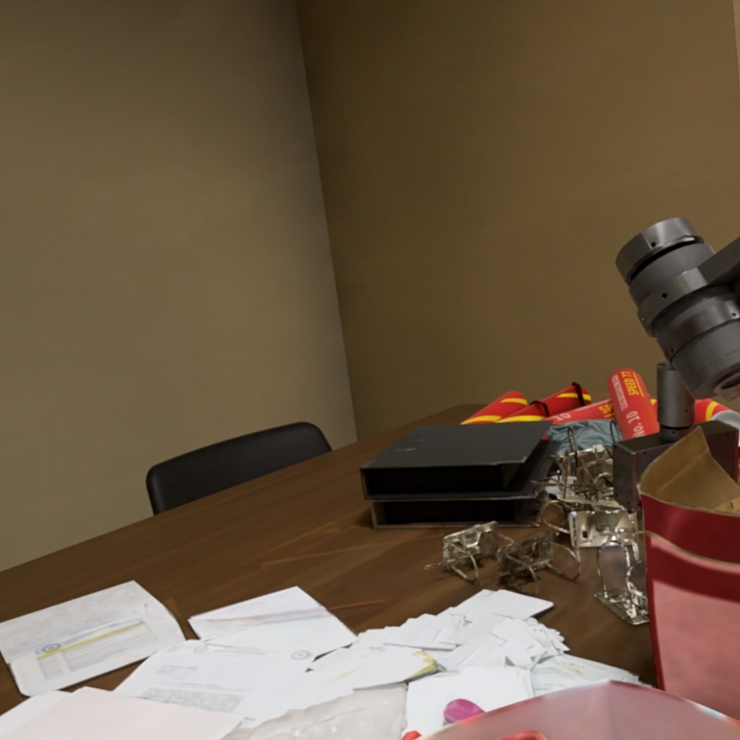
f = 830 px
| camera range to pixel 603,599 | 1057 mm. |
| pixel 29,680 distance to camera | 1052 mm. |
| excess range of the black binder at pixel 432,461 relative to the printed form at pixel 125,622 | 218 mm. |
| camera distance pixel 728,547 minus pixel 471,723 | 419 mm. |
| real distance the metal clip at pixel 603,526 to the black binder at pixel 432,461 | 312 mm. |
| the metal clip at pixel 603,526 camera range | 1217 mm. |
